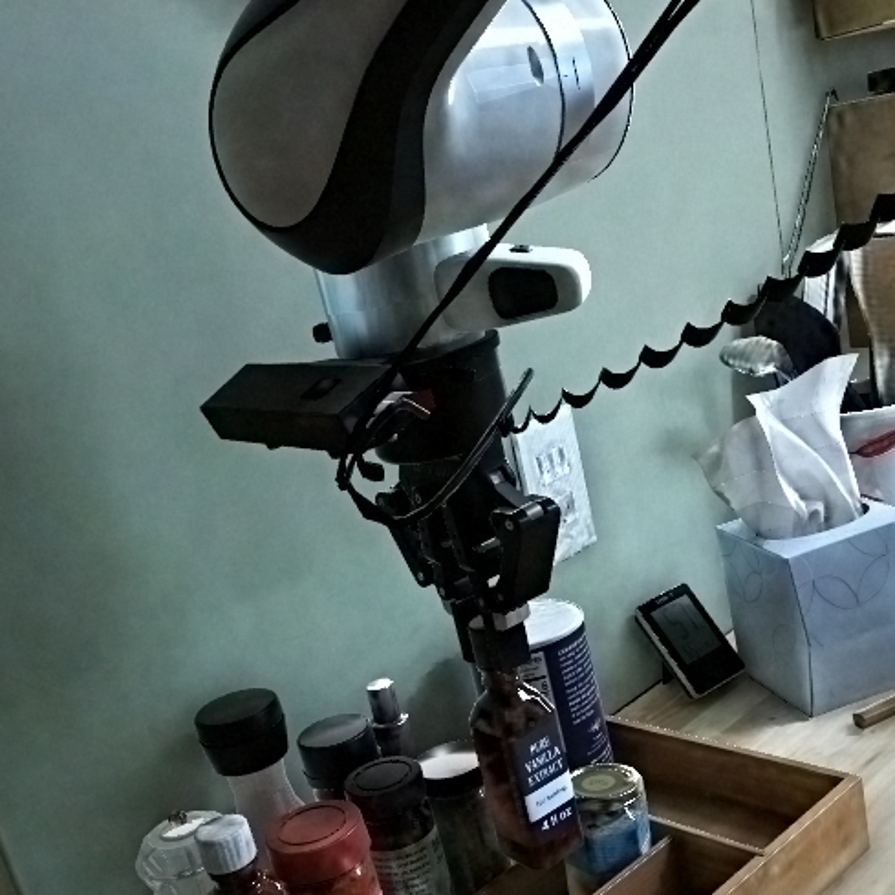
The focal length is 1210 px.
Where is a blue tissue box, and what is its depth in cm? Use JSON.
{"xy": [873, 614], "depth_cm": 90.1}
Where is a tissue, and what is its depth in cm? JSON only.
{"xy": [773, 434], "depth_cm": 89.6}
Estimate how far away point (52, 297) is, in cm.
64.1
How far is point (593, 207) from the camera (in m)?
0.926
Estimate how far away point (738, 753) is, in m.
0.787
